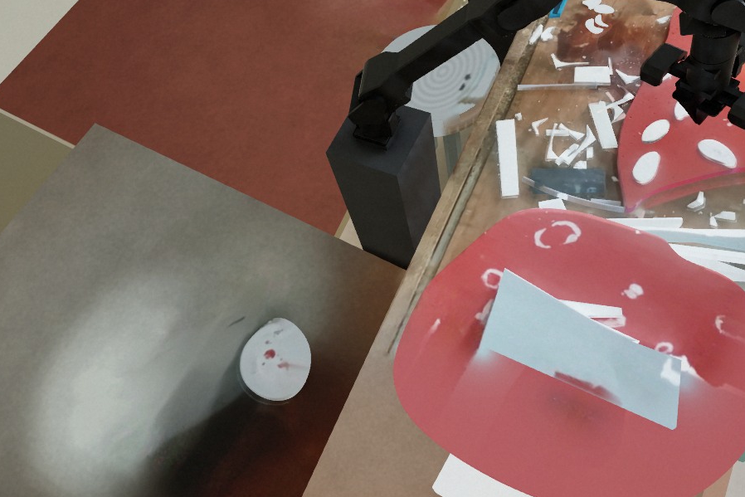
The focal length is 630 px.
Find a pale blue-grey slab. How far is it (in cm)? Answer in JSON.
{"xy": [560, 354], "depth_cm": 81.7}
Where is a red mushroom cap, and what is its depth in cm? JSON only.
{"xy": [658, 464], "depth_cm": 76.5}
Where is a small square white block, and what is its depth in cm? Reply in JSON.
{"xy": [601, 78], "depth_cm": 108.4}
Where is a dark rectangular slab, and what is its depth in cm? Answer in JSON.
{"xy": [580, 179], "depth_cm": 100.8}
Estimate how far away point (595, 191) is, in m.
1.000
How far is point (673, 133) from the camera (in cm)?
100.7
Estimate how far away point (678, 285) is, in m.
0.849
